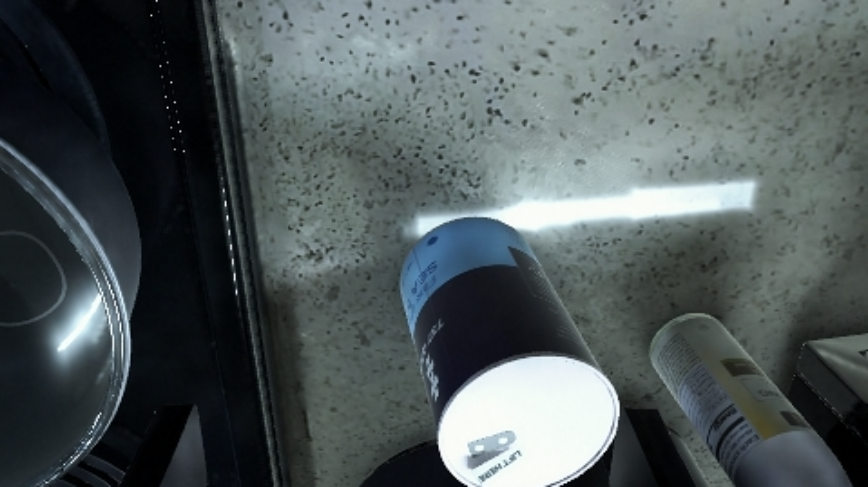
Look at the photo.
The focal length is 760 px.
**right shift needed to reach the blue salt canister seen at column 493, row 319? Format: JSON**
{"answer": true}

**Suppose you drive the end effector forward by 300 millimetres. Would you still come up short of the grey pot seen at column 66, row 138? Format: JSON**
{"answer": false}

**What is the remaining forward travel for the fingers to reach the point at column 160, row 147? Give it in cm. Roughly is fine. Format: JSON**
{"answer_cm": 20}

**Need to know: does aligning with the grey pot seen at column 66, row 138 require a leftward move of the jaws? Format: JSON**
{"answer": true}

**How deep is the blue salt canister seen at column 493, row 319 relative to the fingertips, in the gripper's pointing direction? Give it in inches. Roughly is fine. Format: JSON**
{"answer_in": 7}

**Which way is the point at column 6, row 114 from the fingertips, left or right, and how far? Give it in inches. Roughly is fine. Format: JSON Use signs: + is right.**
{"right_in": -6}

